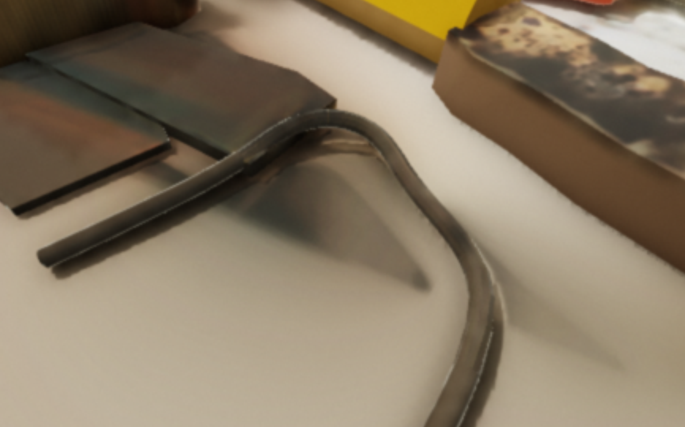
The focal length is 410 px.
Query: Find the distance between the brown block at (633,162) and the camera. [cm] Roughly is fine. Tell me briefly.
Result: Looks like 14 centimetres.
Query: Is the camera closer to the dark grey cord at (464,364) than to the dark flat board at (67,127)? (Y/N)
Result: Y
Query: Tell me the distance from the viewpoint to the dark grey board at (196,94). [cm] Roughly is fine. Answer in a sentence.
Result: I'd estimate 18 centimetres.
